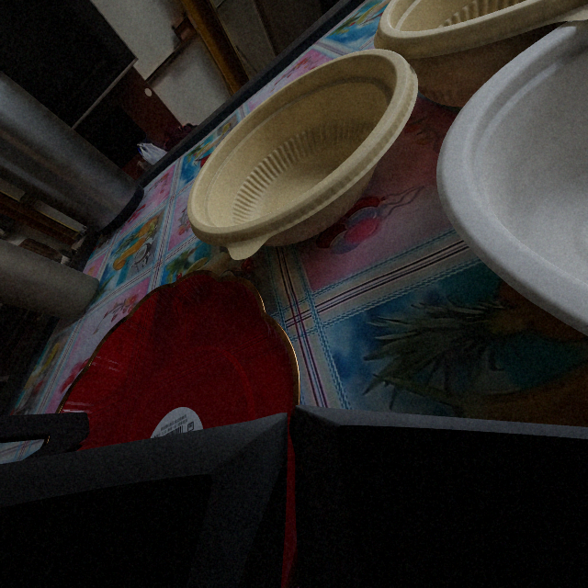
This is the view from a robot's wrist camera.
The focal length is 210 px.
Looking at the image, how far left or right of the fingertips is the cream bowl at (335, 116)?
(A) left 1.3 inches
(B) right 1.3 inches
(B)
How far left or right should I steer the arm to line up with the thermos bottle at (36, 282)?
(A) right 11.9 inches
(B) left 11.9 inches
(B)
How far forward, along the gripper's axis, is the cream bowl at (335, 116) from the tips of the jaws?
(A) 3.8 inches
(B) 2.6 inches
(B)
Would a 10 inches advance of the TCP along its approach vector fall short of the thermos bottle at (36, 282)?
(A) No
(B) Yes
(A)
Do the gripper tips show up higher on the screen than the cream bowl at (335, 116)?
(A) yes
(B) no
(B)
